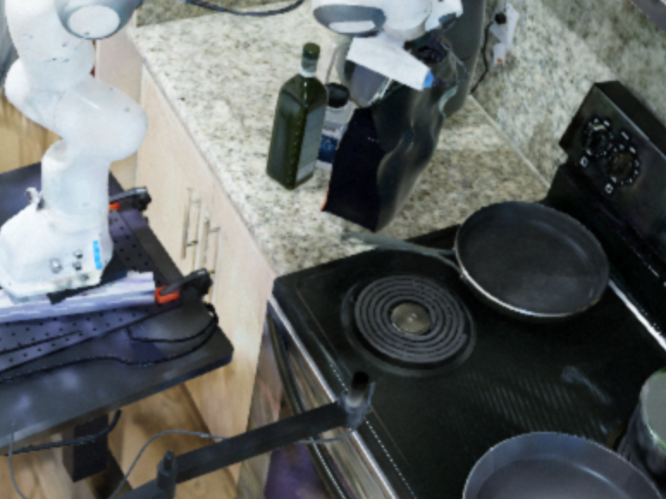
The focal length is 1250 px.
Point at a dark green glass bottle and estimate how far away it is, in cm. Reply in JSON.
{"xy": [302, 150], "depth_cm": 230.7}
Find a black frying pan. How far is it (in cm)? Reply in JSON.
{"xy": [556, 277], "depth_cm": 220.4}
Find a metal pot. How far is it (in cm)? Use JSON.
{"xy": [661, 465], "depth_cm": 186.0}
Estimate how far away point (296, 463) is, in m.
2.21
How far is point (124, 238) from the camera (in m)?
2.36
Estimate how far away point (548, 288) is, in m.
2.18
